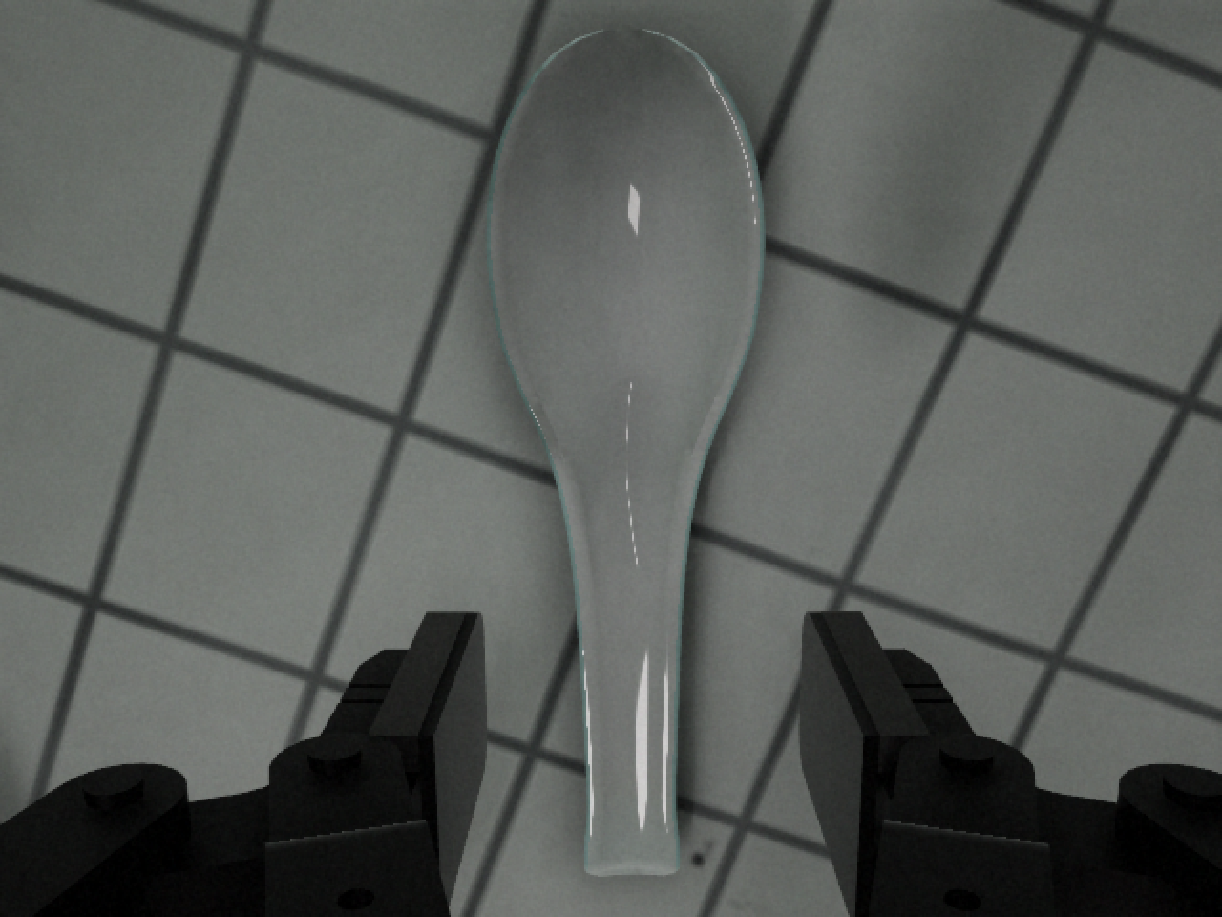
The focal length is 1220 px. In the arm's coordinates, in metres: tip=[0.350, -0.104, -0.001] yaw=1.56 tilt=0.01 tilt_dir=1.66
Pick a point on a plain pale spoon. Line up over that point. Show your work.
Plain pale spoon: at (636, 371)
Where the gripper would land: (637, 590)
Offset right in the image ≈ 0.000 m
Offset up in the image ≈ 0.033 m
Image right, in the arm's axes = (cos(yaw), sin(yaw)) = (cos(1.56), sin(1.56)) = (0.011, 1.000)
Image up, in the arm's axes = (-sin(yaw), cos(yaw)) = (-1.000, 0.011)
Move = offset right × image right + offset up × image up = 0.000 × (0.011, 1.000) + 0.033 × (-1.000, 0.011) = (-0.033, 0.000) m
New position = tip + move = (0.350, -0.104) + (-0.033, 0.000) = (0.317, -0.104) m
Length of the move = √((-0.033)² + 0.000²) = 0.033 m
Lined up before moving (within 0.02 m)? 0.033 ≥ 0.02, so no
